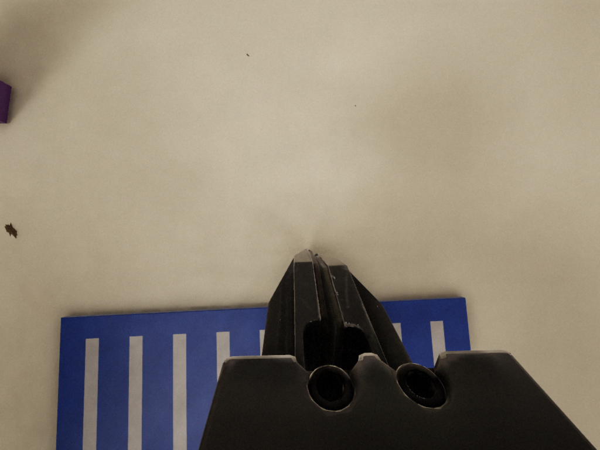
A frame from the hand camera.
the point at (x=241, y=18) depth (m): 0.127
the point at (x=487, y=344) z distance from camera (m): 0.114
measured depth of the point at (x=535, y=418) (m): 0.023
direct distance the point at (x=487, y=344)–the point at (x=500, y=190) (m): 0.076
the point at (x=523, y=194) observed depth (m): 0.120
the point at (x=156, y=227) range from camera (m): 0.117
